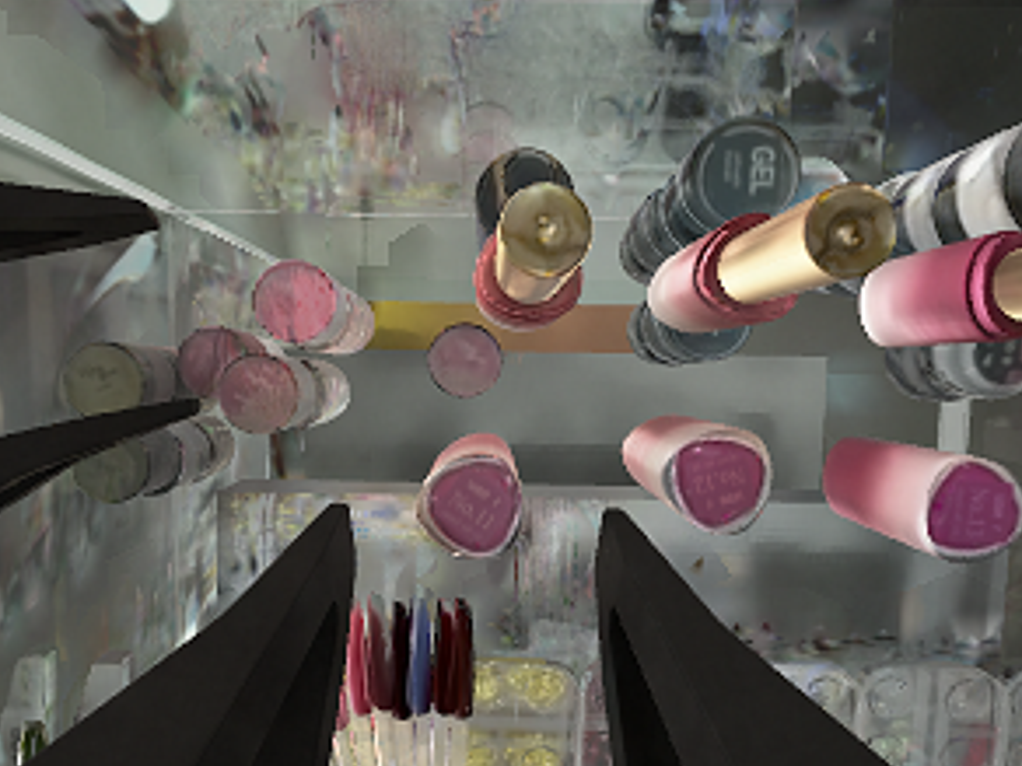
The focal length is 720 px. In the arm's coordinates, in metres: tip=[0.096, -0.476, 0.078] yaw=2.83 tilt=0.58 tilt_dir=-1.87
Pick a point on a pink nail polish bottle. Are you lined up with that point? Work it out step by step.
Pink nail polish bottle: pixel (673, 299)
Going straight down, the gripper lands at: (479, 484)
Gap right in the picture ≈ 0.048 m
Gap up in the picture ≈ 0.045 m
Picture right, in the arm's axes = (cos(yaw), sin(yaw)) = (cos(2.83), sin(2.83)) = (-0.952, 0.307)
Picture up, in the arm's axes = (-sin(yaw), cos(yaw)) = (-0.307, -0.952)
Move = gap right × picture right + gap up × picture up = 0.048 × (-0.952, 0.307) + 0.045 × (-0.307, -0.952) = (-0.060, -0.028) m
Goal = tip + move = (0.096, -0.476) + (-0.060, -0.028) = (0.036, -0.504) m
Distance to move = √((-0.060)² + (-0.028)²) = 0.066 m
Lined up (within 0.02 m)? 0.066 ≥ 0.02, so no
